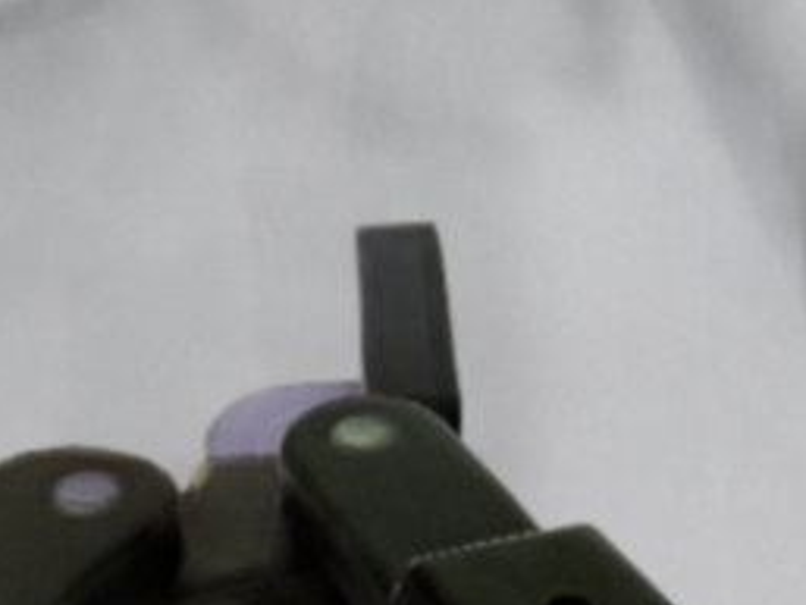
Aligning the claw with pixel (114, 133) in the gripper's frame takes 10 cm to the left and 9 cm down.
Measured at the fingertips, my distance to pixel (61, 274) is 27 cm.
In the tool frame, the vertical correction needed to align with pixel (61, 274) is 10 cm down.
